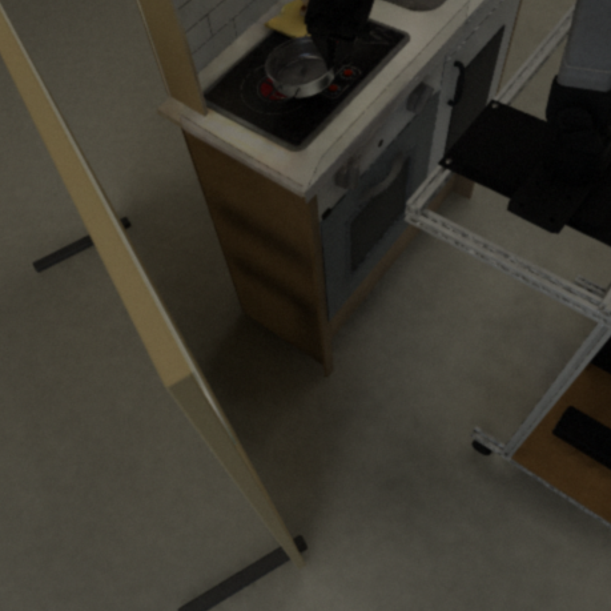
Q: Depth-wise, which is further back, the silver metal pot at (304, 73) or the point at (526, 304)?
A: Between the silver metal pot at (304, 73) and the point at (526, 304), the greater distance from the camera belongs to the point at (526, 304).
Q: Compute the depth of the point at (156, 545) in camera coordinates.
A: The z-distance from the camera to the point at (156, 545) is 1.25m.
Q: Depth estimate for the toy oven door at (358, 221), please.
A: The toy oven door at (358, 221) lies at roughly 1.04m from the camera.
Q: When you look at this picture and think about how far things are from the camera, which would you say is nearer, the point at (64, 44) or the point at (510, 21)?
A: Looking at the point at (64, 44) and the point at (510, 21), what sits nearer the lens is the point at (510, 21).
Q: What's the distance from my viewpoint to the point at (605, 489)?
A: The distance from the camera to the point at (605, 489) comes out to 1.16m.
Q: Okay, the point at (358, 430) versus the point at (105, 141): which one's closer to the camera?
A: Looking at the point at (358, 430) and the point at (105, 141), what sits nearer the lens is the point at (358, 430).
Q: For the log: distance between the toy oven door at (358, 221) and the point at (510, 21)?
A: A string stretched from the toy oven door at (358, 221) to the point at (510, 21) would measure 0.49m.
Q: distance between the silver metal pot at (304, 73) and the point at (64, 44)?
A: In the real scene, the silver metal pot at (304, 73) and the point at (64, 44) are separated by 1.58m, point to point.
